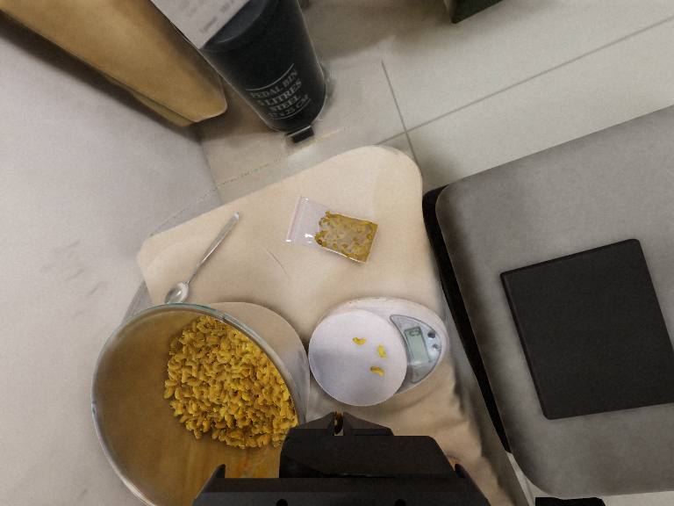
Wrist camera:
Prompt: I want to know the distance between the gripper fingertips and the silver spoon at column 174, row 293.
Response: ~283 mm

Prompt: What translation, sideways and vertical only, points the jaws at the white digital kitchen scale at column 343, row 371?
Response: right by 6 mm / up by 7 mm

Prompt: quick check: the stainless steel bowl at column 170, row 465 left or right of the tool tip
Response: left

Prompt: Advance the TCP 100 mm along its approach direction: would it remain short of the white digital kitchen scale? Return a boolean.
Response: false

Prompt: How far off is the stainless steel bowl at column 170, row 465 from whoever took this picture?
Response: ~239 mm

